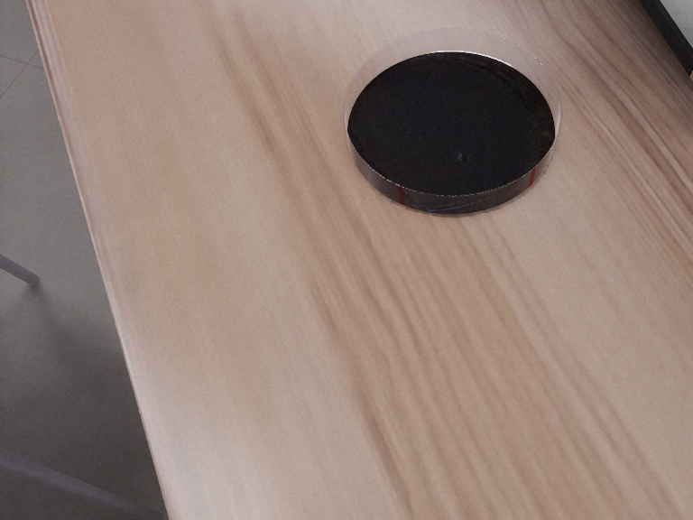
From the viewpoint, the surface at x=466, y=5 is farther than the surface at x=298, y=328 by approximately 7.4 centimetres.
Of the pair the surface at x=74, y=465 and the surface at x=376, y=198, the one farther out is the surface at x=74, y=465.
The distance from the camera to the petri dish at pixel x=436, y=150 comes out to 32.1 centimetres.
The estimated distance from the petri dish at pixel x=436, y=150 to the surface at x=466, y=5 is 8.5 centimetres.
